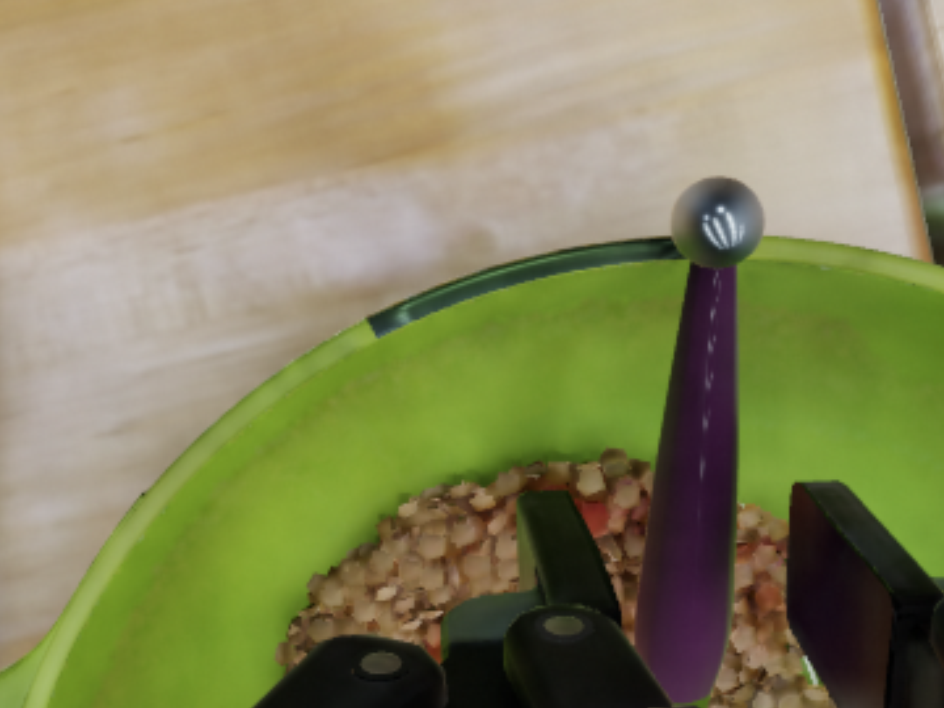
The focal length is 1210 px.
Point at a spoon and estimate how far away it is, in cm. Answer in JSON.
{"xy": [675, 570], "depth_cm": 17.4}
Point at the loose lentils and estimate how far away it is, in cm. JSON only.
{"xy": [373, 609], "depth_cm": 22.4}
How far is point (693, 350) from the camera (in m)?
0.15
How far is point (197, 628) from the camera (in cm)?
20.7
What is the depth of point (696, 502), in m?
0.17
